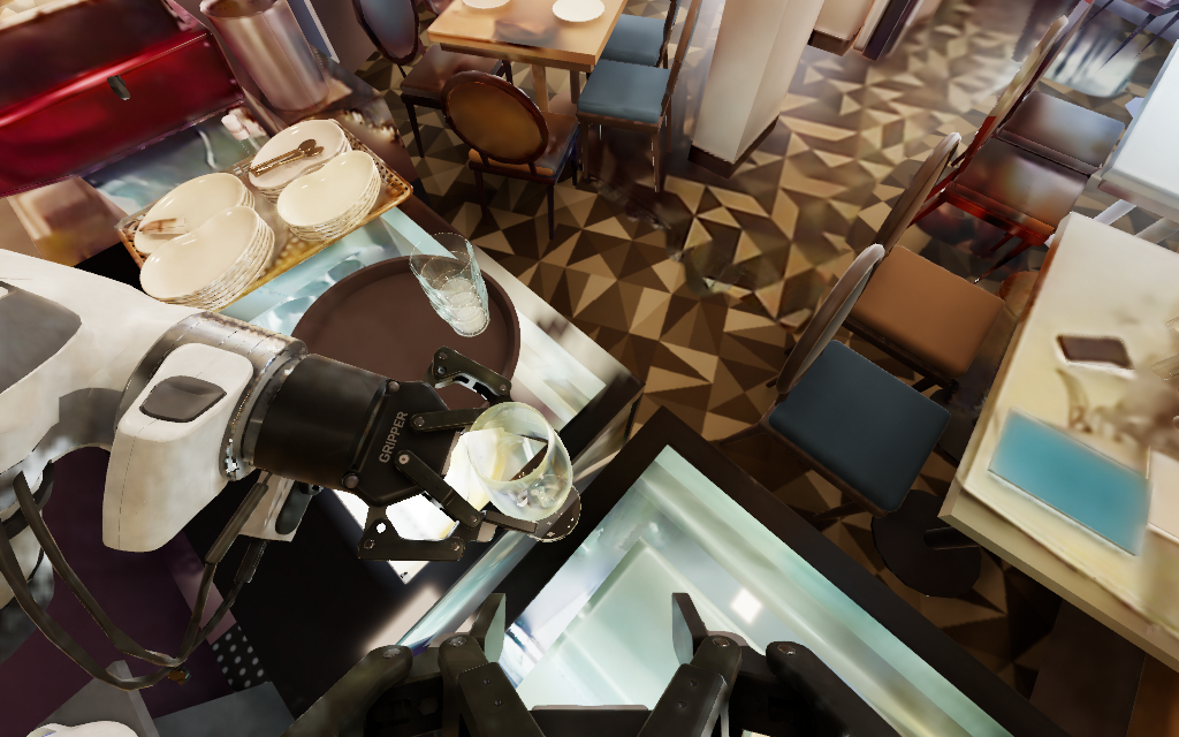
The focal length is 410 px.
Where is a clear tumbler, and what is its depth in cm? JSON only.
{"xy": [457, 263], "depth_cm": 59.3}
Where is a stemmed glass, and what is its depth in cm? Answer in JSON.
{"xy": [534, 450], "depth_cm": 32.7}
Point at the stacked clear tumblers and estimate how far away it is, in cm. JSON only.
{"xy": [479, 319], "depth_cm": 62.3}
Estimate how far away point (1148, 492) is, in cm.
94.8
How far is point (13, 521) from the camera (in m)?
0.165
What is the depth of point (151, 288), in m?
0.625
